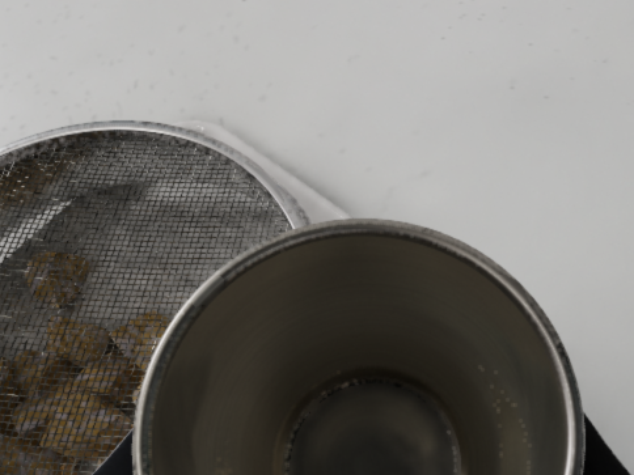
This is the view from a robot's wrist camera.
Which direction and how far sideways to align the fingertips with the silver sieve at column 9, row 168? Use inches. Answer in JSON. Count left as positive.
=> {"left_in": 7}
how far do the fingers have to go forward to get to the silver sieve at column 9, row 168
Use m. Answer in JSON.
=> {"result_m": 0.16}
